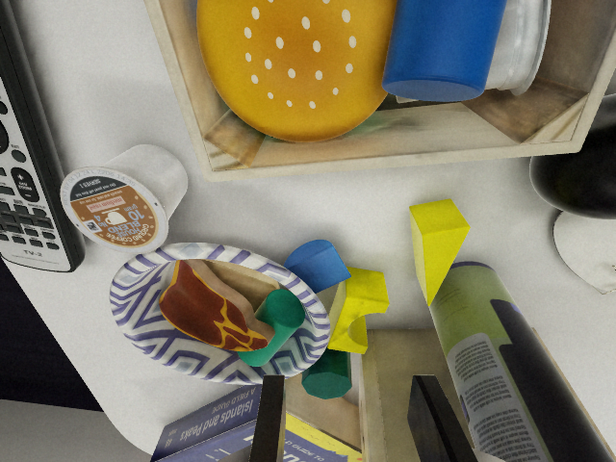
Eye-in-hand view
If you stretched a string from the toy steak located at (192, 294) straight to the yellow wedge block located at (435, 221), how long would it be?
The distance separating the toy steak located at (192, 294) and the yellow wedge block located at (435, 221) is roughly 6.4 inches.

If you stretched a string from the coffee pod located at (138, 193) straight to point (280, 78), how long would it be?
The distance separating the coffee pod located at (138, 193) and point (280, 78) is roughly 3.5 inches.

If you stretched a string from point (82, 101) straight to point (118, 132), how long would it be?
The distance separating point (82, 101) and point (118, 132) is roughly 0.8 inches.

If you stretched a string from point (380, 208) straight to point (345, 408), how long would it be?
The distance separating point (380, 208) and point (345, 408) is roughly 9.6 inches.

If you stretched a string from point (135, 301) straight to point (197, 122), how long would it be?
The distance separating point (135, 301) and point (197, 122) is roughly 6.3 inches.

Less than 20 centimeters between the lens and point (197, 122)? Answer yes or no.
Yes.

